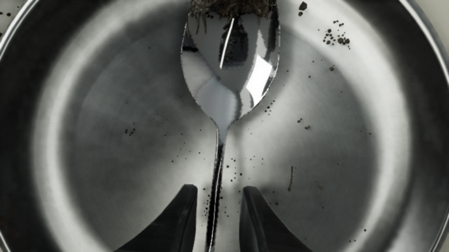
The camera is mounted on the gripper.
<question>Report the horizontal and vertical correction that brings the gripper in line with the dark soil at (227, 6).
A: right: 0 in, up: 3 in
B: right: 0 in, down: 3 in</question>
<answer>A</answer>
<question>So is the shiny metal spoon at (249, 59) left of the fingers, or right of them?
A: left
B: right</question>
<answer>B</answer>
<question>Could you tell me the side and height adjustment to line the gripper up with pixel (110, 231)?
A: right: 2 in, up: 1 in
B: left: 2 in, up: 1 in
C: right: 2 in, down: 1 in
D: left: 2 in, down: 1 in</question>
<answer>D</answer>
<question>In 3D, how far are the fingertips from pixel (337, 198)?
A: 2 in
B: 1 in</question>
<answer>A</answer>
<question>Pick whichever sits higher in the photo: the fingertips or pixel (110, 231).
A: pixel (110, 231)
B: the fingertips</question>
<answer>B</answer>
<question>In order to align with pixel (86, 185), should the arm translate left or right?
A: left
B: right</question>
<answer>A</answer>
